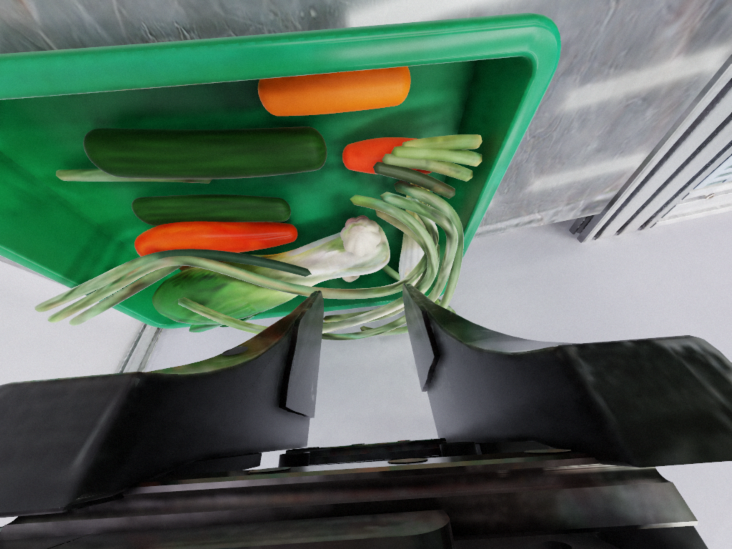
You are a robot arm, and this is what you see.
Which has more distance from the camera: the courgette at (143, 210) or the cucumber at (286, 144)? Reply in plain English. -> The courgette is more distant.
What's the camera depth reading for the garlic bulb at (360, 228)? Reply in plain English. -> About 18.1 centimeters from the camera.
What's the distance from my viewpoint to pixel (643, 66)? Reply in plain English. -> It's about 16.3 centimeters away.
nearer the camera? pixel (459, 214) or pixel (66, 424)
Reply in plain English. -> Pixel (66, 424) is the nearer one.
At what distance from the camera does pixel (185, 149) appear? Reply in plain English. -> Approximately 14.6 centimeters.
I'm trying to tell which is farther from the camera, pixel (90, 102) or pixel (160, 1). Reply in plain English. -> Pixel (90, 102) is further away.
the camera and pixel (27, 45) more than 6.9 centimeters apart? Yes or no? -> yes
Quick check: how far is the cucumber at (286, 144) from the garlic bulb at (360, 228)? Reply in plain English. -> Straight line: 7.8 centimeters.
